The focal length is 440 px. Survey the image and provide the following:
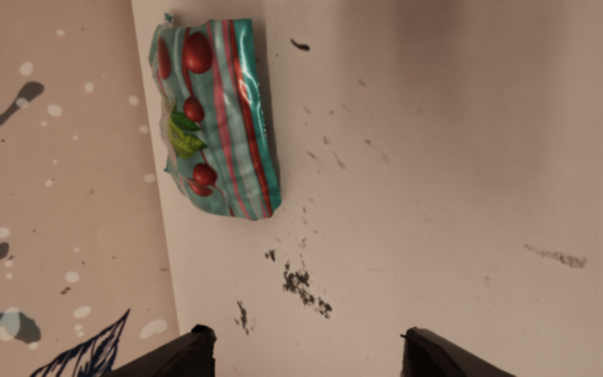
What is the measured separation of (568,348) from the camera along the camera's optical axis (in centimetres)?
16.3

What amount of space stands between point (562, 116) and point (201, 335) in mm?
135

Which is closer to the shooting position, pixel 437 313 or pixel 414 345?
pixel 414 345

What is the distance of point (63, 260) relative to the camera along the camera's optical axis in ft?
1.371

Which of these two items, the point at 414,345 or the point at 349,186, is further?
the point at 349,186

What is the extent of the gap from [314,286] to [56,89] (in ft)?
0.963

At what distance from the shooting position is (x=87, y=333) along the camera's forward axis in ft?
1.449

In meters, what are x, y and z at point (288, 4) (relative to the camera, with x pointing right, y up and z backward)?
(-0.007, 0.100, -0.240)

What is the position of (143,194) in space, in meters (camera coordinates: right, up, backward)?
(-0.162, -0.006, -0.452)

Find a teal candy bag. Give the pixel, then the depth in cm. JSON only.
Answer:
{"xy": [184, 71], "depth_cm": 24.5}

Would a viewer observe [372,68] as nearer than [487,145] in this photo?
No

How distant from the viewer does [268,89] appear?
26.9 cm

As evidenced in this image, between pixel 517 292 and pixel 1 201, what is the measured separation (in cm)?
40.0

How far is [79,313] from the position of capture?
1.425 ft

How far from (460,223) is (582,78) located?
71mm

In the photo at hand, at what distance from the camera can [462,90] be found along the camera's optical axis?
174 mm

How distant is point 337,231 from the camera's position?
0.809 ft

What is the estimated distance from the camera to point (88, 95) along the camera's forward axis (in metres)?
0.407
